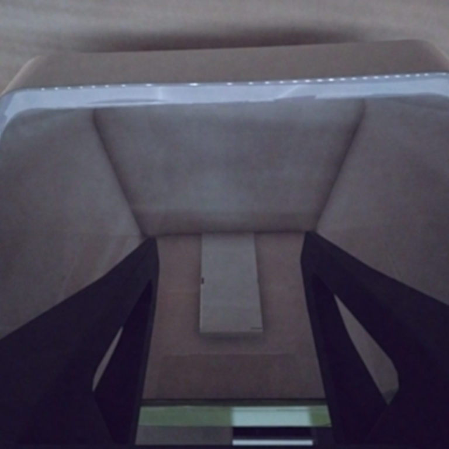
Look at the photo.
required lateral move for point [268, 27]:
Right.
point [251, 24] distance from fingertips:
89mm.
end effector to point [268, 27] axial:
62mm.
